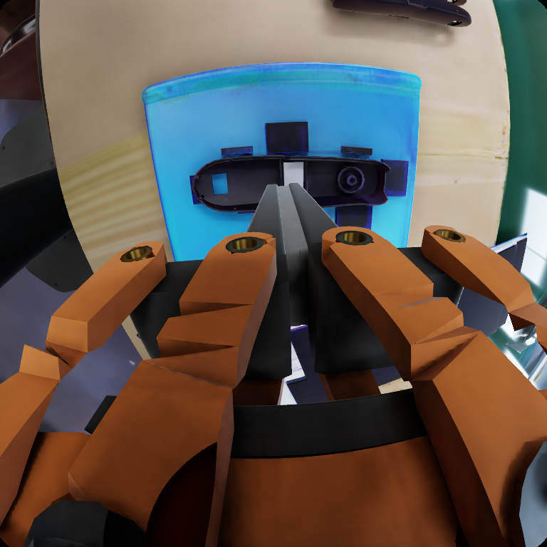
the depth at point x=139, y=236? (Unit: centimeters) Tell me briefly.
About 16.3 centimetres from the camera.
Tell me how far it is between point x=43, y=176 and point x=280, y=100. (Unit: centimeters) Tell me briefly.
Close to 51.2 centimetres.
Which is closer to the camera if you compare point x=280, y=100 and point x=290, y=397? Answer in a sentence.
That would be point x=280, y=100.
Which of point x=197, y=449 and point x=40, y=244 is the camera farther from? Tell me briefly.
Probably point x=40, y=244.
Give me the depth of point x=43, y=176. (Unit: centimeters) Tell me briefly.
Looks like 34.1 centimetres.
